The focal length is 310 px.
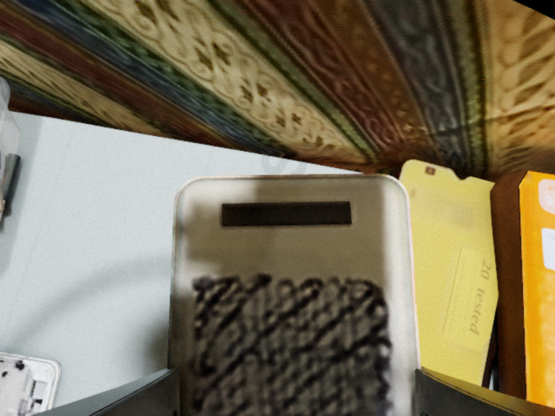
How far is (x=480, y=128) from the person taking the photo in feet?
0.515

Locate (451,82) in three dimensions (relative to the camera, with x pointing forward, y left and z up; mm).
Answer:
(126, -72, 52)

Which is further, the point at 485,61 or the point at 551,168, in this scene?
the point at 551,168

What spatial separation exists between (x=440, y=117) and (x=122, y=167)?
0.187 metres

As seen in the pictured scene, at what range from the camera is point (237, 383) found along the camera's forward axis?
8.7 centimetres

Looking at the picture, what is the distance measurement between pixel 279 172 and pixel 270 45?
8.7cm

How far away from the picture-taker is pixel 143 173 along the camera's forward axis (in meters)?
0.195

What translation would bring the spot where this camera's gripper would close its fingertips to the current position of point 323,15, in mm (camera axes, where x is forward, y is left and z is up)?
(10, -10, 114)

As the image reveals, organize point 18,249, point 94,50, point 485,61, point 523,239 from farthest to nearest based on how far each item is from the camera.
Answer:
1. point 18,249
2. point 523,239
3. point 94,50
4. point 485,61

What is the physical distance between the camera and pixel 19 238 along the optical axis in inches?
7.52

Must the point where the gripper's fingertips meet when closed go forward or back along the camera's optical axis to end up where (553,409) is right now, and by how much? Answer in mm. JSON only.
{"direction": "back", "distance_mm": 35}

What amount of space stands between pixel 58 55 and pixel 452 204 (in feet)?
0.712

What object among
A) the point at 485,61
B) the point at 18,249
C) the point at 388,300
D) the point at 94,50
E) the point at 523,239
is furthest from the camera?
the point at 18,249

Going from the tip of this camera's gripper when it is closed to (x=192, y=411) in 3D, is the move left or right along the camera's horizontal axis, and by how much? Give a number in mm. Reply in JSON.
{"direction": "left", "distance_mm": 29}

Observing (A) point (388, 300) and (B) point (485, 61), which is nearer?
(A) point (388, 300)

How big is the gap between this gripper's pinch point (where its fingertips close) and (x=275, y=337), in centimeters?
1.6

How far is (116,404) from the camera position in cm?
5.4

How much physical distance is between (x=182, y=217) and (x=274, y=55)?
0.072 m

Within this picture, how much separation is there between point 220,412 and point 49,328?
0.500 ft

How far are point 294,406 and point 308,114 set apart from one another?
0.132 metres

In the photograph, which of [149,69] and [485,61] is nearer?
[485,61]

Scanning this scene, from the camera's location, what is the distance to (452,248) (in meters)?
0.171

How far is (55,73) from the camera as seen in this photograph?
0.164 metres

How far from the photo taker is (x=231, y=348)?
88mm

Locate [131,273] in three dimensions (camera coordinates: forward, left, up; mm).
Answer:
(184, 88, -39)

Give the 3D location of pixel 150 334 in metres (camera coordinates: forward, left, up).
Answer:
(0.178, 0.074, -0.073)

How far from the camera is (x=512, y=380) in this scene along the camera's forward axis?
5.94 inches
